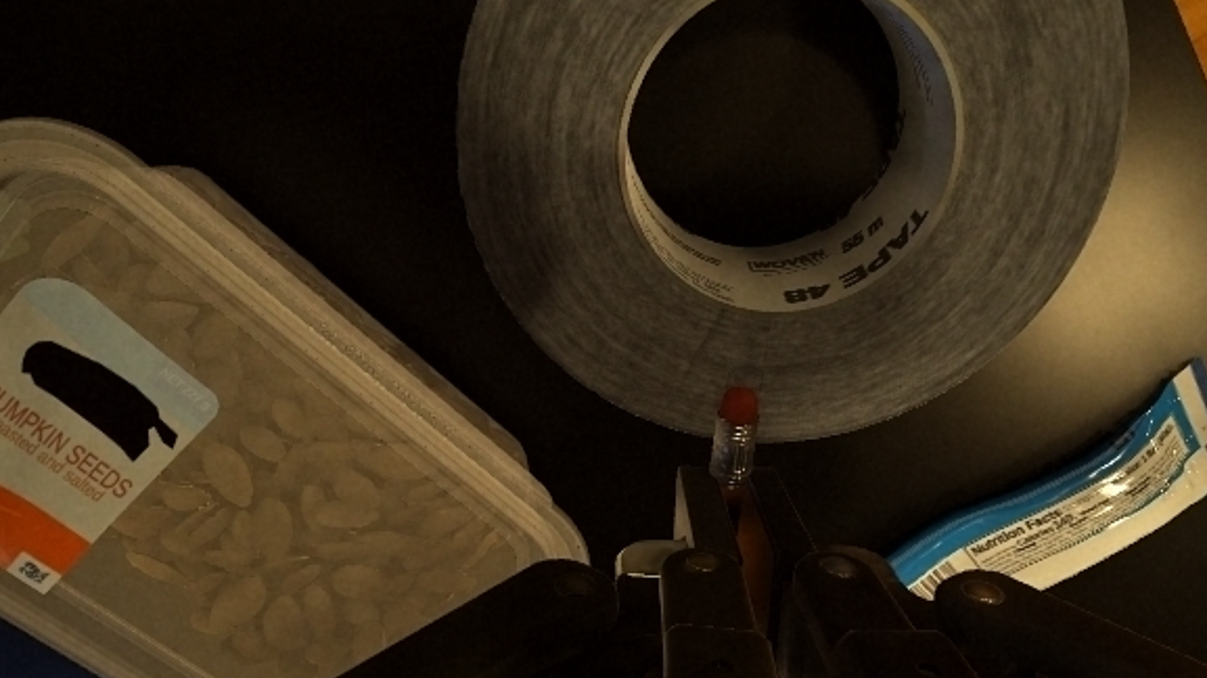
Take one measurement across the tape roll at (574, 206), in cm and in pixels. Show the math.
Physical size ≈ 15.5 cm
Opposite edges: (456, 161), (1117, 161)
Size in pixels = 1117 − 456 = 661 px
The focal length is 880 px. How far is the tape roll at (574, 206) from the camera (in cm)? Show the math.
Distance = focal length × physical size / size in pixels = 880 × 15.5 / 661 = 20.6 cm
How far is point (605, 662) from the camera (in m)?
0.115
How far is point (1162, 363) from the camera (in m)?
0.281
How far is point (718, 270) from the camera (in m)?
0.241
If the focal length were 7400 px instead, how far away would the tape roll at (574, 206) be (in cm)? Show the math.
Distance = focal length × physical size / size in pixels = 7400 × 15.5 / 661 = 173.5 cm
